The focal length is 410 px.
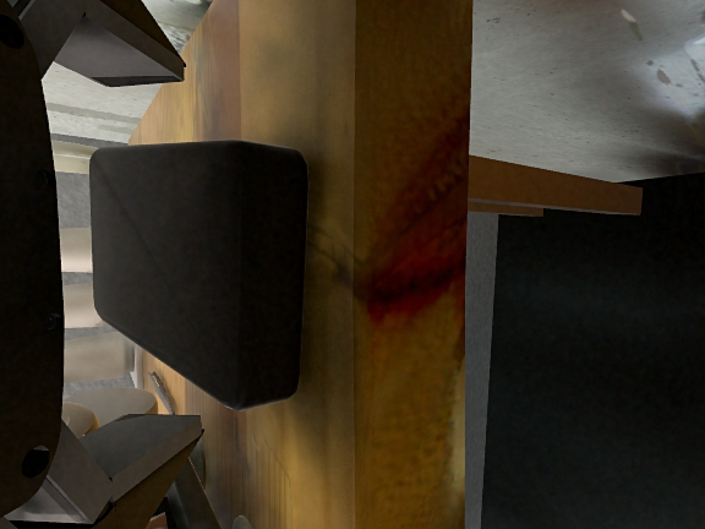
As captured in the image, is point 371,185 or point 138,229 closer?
point 371,185

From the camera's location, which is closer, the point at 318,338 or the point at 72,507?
the point at 72,507

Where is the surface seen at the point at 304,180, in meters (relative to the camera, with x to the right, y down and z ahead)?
(-0.013, -0.025, 0.123)

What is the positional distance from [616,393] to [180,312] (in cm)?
90.1

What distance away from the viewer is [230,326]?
0.126 m

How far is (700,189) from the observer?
0.648 m

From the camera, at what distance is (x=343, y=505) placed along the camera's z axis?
11.7 cm

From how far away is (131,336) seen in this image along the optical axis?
0.183m

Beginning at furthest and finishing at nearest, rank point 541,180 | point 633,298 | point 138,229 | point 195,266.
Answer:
point 633,298 → point 541,180 → point 138,229 → point 195,266

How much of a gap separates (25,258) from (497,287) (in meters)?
1.048

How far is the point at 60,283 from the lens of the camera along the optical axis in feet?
0.256

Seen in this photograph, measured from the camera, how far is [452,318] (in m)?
0.124

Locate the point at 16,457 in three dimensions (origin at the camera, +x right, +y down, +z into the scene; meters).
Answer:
(-0.051, 0.030, 0.070)

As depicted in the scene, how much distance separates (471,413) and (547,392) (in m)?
0.208

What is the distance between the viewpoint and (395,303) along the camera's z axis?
11.2 centimetres

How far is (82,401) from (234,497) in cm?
10.5

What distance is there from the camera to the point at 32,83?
0.074 m

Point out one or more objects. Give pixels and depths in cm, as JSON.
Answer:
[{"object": "black block", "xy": [189, 262], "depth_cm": 14.2}]
